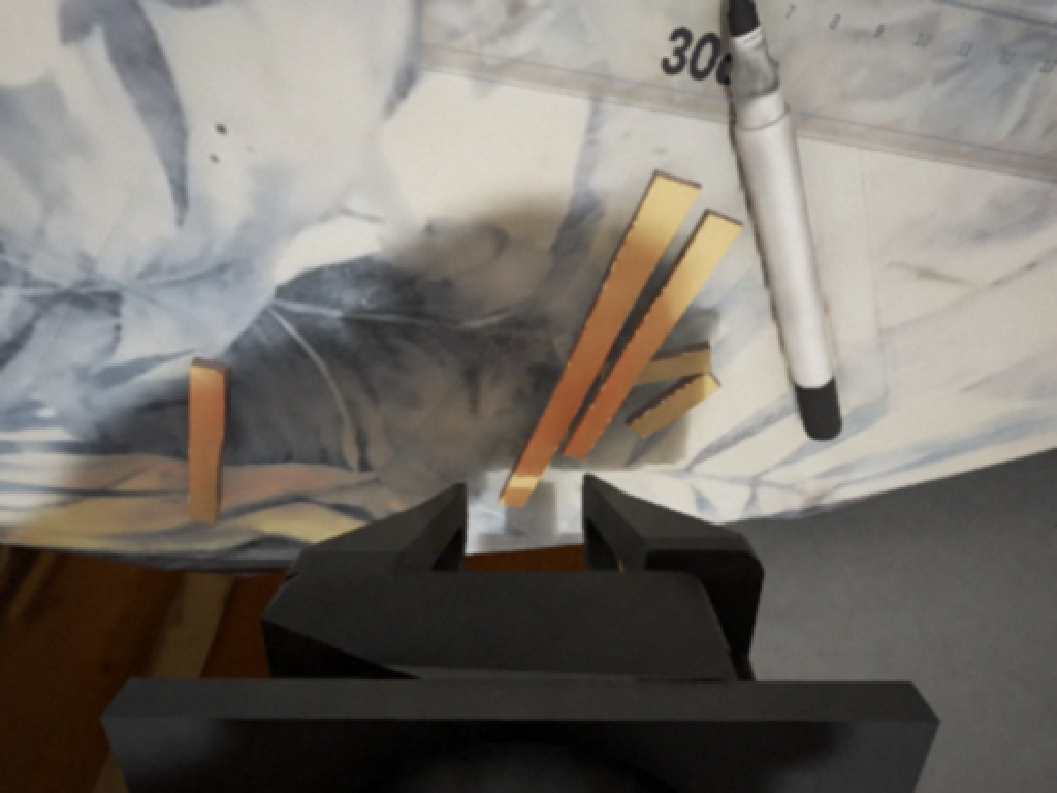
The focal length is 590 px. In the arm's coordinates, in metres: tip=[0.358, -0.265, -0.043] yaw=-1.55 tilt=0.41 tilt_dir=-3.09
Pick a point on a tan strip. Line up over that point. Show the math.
Tan strip: at (618, 381)
Spot straight below the gripper: (523, 405)
Offset right in the picture ≈ 0.029 m
Offset up in the picture ≈ 0.020 m
Picture right, in the arm's axes = (cos(yaw), sin(yaw)) = (cos(-1.55), sin(-1.55)) = (0.021, -1.000)
Picture up, in the arm's axes = (-sin(yaw), cos(yaw)) = (1.000, 0.021)
Move = offset right × picture right + offset up × picture up = 0.029 × (0.021, -1.000) + 0.020 × (1.000, 0.021) = (0.021, -0.029) m
Goal = tip + move = (0.358, -0.265) + (0.021, -0.029) = (0.379, -0.294) m
Distance to move = √(0.021² + (-0.029)²) = 0.036 m
Lined up to begin with (within 0.02 m)? 0.036 ≥ 0.02, so no
